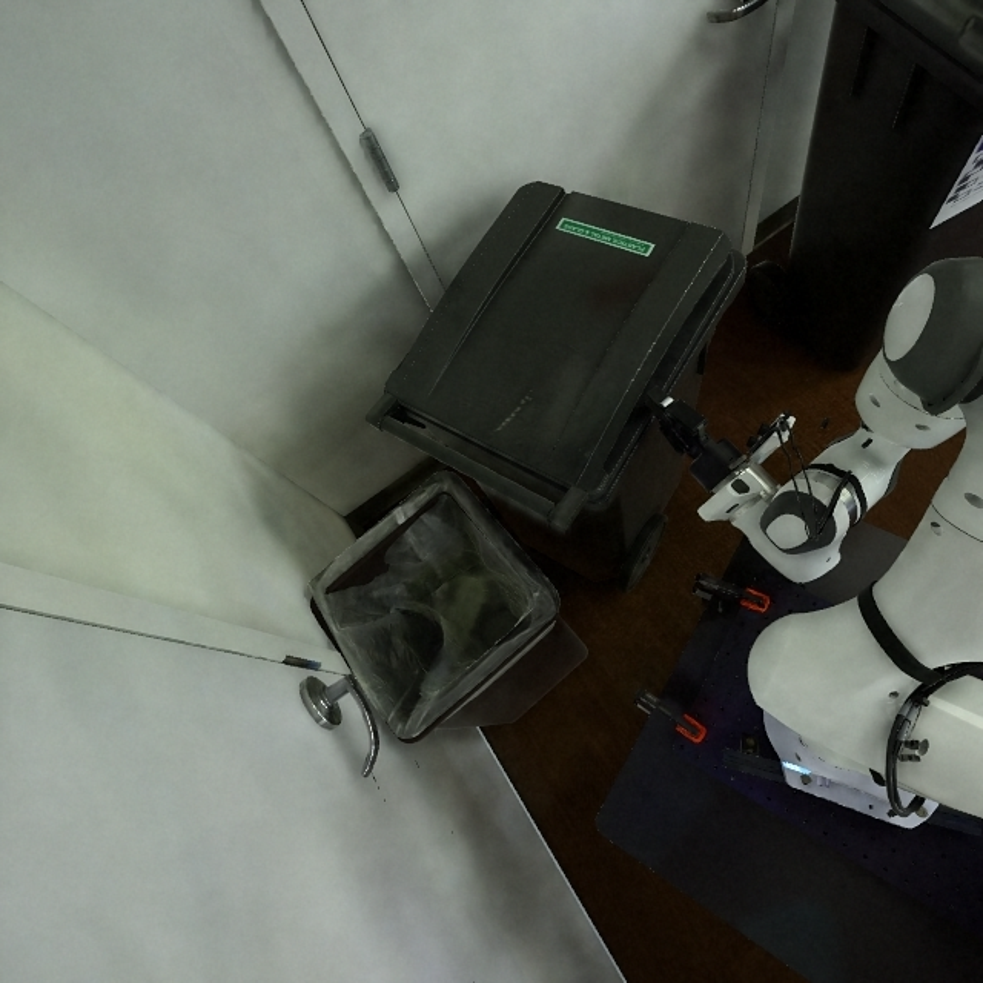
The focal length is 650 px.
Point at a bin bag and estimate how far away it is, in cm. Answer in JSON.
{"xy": [393, 652], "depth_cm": 128.3}
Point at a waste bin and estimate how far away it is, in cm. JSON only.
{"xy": [558, 650], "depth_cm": 145.1}
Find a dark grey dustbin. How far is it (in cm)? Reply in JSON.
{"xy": [562, 301], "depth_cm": 112.8}
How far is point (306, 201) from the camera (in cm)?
115.7
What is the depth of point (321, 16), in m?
0.938
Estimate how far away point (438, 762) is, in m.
1.335
